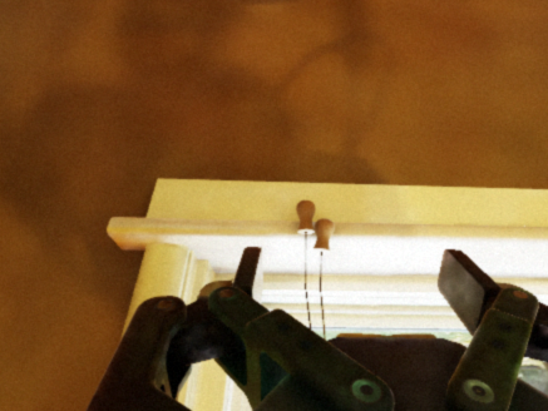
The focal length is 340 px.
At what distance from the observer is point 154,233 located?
13.36 inches

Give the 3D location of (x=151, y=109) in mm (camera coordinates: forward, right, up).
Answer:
(496, -164, 128)

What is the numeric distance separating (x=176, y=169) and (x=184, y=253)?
4.94 inches

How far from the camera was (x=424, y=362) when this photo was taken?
0.083m

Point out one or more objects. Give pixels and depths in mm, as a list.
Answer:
- blind cord fitting [322,226]: 310 mm

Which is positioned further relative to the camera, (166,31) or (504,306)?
(166,31)

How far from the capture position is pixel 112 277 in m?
0.351

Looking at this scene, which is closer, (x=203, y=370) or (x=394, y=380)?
(x=394, y=380)

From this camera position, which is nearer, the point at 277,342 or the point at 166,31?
the point at 277,342

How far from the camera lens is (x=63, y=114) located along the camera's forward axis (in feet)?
1.622

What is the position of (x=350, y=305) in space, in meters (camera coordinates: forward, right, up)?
(0.416, 0.098, -0.127)

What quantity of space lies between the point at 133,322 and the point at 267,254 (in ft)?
0.873

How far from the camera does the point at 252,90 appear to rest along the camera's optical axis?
514mm

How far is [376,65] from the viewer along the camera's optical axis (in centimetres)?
54.2

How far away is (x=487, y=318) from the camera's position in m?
0.089

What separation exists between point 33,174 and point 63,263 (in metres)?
0.137

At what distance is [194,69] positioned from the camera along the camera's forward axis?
0.546m

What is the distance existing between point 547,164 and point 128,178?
52.4cm
